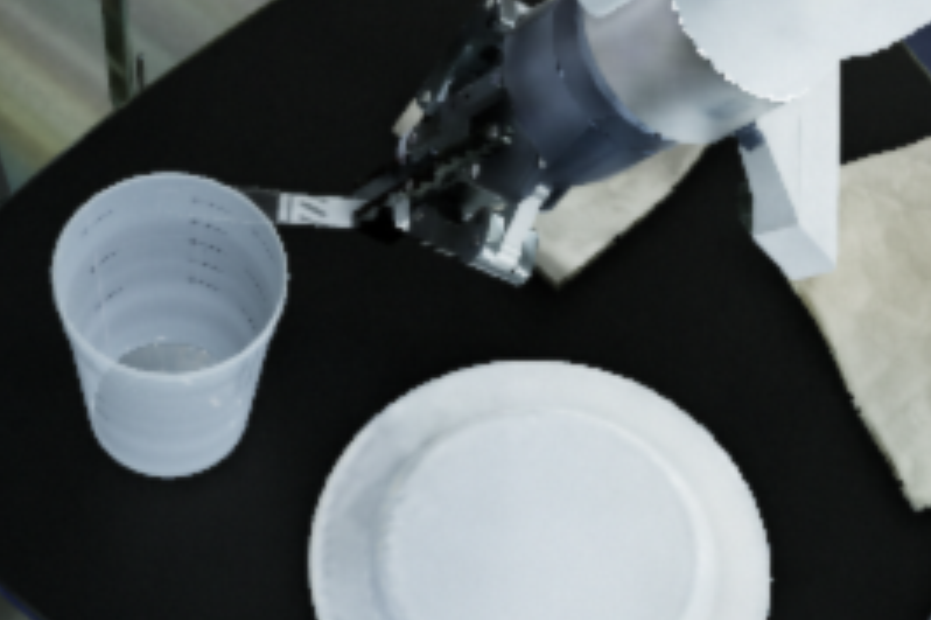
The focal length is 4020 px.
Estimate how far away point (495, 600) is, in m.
1.638
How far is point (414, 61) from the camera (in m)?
1.777
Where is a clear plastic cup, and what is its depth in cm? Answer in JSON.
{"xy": [190, 348], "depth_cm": 169.3}
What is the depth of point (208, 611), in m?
1.640
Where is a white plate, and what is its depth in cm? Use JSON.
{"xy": [540, 513], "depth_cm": 165.9}
